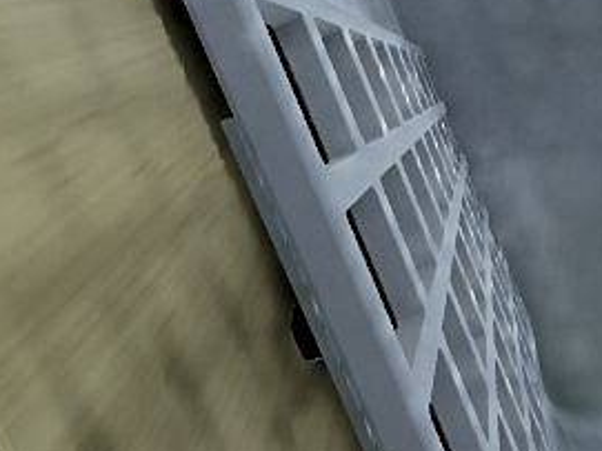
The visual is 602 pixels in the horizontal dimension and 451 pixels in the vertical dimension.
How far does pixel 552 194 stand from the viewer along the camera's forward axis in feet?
1.428

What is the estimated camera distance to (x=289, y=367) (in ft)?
0.836

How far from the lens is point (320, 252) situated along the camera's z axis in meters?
0.107

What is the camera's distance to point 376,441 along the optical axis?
4.37 inches

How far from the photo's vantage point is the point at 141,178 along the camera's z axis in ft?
0.684

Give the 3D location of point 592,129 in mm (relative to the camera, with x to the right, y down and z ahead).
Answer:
(168, -55, 423)

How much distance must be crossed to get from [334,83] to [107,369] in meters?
0.074

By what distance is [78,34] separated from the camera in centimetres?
20.6

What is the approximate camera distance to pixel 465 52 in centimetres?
42.7

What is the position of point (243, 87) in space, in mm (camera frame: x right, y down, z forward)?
(-7, -18, 105)

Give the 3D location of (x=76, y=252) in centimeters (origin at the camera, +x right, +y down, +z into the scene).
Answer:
(-4.3, 0.5, 17.2)

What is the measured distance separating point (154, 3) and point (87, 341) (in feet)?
0.435

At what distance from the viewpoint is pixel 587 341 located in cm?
45.0

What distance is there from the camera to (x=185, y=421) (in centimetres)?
18.6
